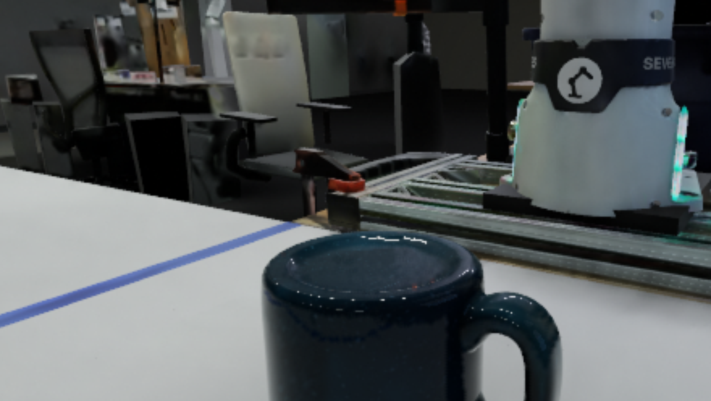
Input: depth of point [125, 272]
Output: 53.9 cm
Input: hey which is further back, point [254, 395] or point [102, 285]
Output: Point [102, 285]
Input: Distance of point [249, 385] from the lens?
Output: 34.8 cm
